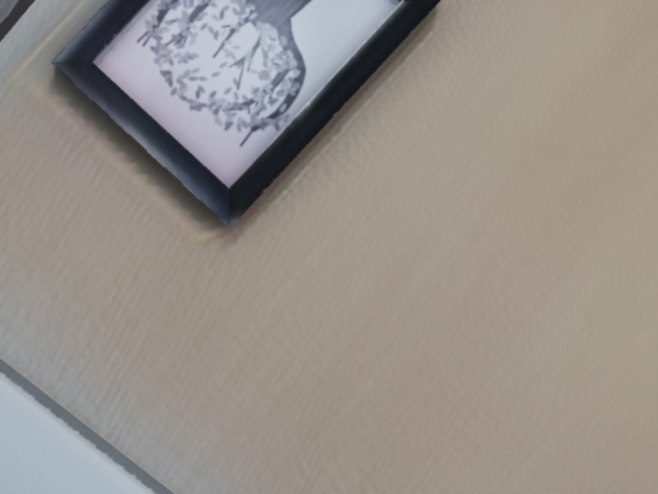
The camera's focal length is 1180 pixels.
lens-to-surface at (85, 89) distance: 75.9cm.
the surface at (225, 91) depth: 77.2cm.
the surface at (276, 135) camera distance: 77.6cm.
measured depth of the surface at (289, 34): 77.4cm.
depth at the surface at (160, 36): 76.8cm.
